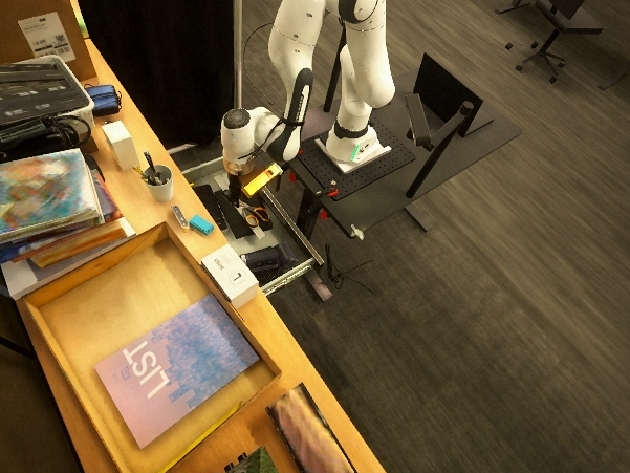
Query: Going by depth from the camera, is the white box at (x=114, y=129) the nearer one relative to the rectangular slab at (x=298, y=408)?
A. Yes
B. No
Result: B. No
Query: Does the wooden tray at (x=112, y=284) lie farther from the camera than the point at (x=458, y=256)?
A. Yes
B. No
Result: B. No
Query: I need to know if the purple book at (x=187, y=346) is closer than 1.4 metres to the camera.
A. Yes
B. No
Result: A. Yes
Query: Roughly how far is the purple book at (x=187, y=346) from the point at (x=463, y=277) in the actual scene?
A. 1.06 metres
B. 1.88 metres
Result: B. 1.88 metres
